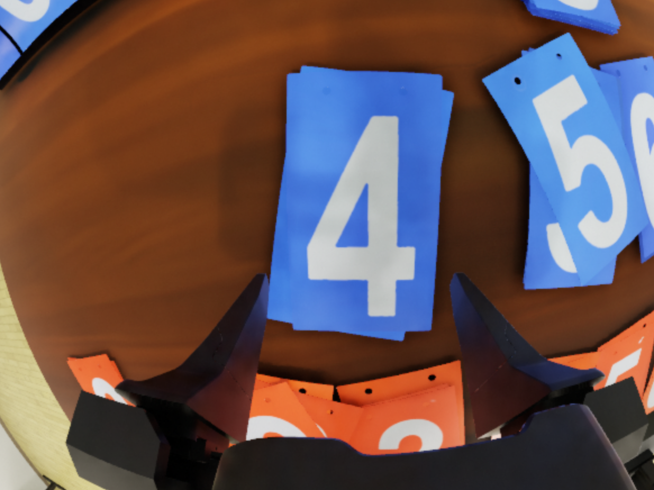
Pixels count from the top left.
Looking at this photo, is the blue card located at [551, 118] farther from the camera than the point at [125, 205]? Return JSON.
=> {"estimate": false}
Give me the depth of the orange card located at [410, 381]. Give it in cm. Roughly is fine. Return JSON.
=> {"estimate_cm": 17}
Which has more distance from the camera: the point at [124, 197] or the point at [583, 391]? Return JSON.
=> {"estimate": "point at [124, 197]"}
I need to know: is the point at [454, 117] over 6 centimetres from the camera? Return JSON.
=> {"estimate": true}
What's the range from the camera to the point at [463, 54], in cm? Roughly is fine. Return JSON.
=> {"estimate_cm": 13}
